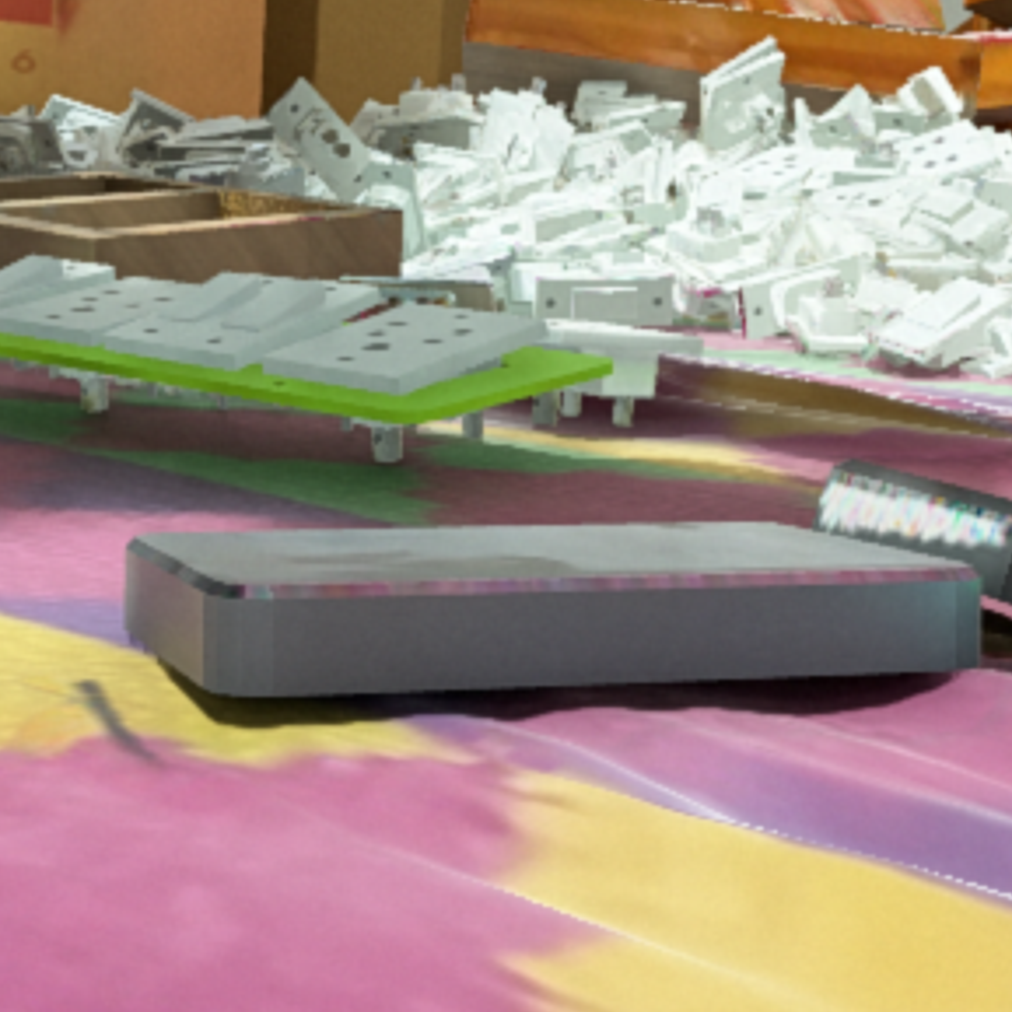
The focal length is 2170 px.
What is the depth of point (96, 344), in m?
0.543
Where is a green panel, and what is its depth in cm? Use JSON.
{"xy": [421, 372], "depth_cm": 48.1}
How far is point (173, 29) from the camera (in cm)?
223.4
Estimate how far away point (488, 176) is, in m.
0.991
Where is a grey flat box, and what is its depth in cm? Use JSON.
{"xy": [845, 618], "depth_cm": 28.7}
